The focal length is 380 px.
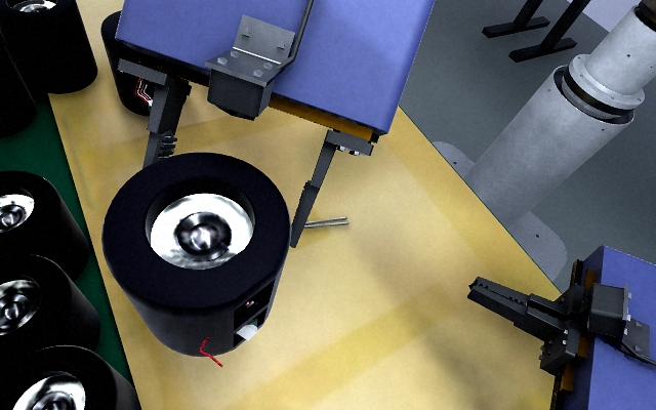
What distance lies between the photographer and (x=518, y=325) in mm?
289

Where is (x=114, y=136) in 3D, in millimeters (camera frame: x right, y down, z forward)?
(-275, -88, 494)

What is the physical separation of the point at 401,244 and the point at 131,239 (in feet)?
1.229

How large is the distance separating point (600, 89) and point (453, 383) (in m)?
0.557

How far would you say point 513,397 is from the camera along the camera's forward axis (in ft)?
1.373

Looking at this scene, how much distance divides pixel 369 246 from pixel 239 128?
24.9 centimetres

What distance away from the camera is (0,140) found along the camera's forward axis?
0.488 m

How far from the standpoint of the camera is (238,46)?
7.48 inches

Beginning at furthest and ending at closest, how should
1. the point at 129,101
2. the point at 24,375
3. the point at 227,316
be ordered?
1. the point at 129,101
2. the point at 24,375
3. the point at 227,316

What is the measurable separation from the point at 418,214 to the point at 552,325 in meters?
0.275

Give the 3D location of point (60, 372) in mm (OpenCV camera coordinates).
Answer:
(-198, 124, 285)

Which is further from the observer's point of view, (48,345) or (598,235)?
(598,235)

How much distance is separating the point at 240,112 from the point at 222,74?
0.017 metres

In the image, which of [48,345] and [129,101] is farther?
[129,101]

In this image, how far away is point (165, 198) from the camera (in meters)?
0.196

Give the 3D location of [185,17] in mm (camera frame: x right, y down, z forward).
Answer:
(-71, -93, 190)

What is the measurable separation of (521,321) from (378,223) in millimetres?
245

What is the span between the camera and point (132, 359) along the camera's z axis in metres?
0.360

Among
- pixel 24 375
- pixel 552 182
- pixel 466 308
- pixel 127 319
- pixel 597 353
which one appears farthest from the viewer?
pixel 552 182

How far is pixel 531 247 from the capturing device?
112.6cm

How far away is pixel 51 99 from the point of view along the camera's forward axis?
504mm

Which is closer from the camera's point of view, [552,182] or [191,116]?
[191,116]

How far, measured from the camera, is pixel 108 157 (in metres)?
0.475
